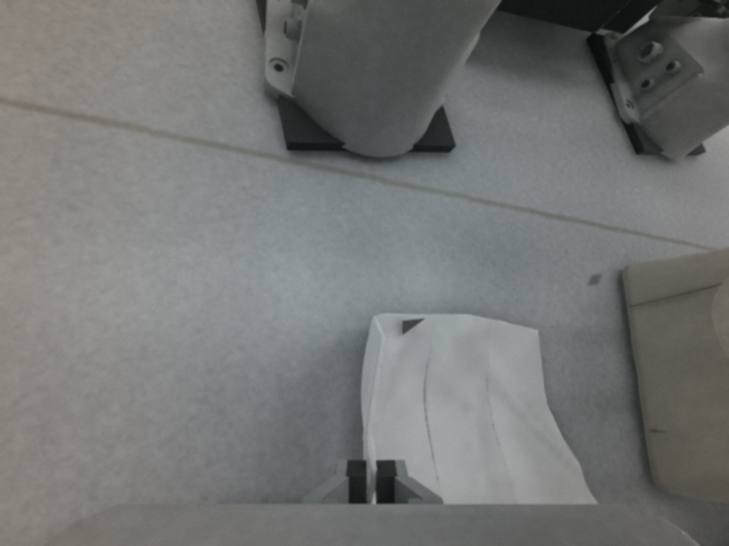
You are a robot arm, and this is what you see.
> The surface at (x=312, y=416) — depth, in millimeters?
243
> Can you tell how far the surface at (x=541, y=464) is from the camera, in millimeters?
282
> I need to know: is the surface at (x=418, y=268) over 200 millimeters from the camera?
Yes.
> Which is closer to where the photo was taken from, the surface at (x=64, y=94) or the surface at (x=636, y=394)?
surface at (x=64, y=94)
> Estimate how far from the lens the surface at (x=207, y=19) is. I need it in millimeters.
302
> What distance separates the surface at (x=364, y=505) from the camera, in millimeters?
122
